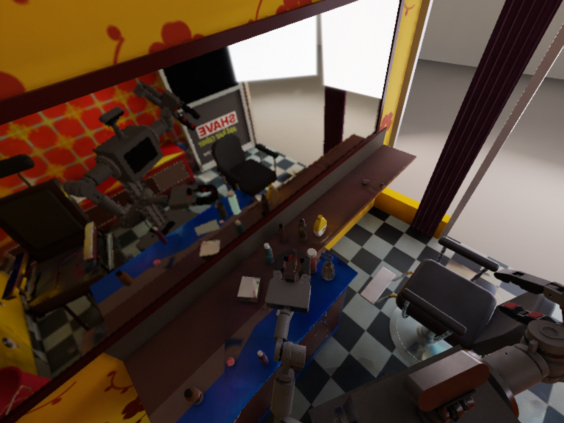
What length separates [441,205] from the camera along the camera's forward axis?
86.10 inches

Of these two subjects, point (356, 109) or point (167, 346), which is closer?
point (167, 346)

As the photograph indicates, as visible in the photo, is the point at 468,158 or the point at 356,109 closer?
the point at 356,109

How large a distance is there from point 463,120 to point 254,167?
1.495 meters

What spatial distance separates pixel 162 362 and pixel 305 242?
956 mm

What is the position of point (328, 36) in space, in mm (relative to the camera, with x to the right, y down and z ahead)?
(213, -802, 1150)

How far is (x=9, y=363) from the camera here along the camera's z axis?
84.0cm

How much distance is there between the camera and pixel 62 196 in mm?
720

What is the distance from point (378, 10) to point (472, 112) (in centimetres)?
91.0

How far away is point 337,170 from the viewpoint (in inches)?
71.83

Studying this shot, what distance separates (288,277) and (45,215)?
825mm

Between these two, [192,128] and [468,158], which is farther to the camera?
[468,158]

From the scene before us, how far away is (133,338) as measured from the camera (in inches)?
46.56

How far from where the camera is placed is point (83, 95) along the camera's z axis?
64.0 centimetres

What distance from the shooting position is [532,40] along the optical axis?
4.224 ft

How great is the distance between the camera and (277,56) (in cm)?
101.0

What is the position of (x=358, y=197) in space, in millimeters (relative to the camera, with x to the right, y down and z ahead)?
(544, -96, 1783)

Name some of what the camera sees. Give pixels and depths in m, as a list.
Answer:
- rectangular box (254, 284): 1.344 m
- dark maroon curtain (512, 34): 1.313 m
